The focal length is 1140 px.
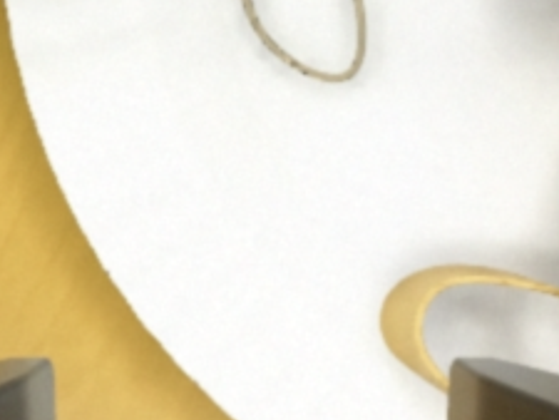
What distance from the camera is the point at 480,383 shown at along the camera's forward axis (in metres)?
0.100

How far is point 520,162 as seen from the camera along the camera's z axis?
196 millimetres

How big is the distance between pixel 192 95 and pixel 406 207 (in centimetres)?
4.2

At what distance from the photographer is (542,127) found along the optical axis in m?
0.196

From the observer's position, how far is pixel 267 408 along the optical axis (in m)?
0.188

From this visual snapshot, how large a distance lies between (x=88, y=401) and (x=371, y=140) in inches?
2.70

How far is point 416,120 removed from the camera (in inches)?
7.71

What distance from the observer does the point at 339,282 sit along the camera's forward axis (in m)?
0.193

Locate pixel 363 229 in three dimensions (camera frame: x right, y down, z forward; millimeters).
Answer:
(15, 3, 197)

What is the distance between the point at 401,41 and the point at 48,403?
0.106m

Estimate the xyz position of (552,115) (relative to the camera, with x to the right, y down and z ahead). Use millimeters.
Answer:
(46, -16, 196)

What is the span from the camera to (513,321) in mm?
199

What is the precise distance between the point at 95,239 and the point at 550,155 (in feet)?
0.257

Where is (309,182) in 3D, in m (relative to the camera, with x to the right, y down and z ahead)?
(0.005, -0.005, 0.196)

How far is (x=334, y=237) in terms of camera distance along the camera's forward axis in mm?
195

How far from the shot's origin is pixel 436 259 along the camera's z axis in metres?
0.198
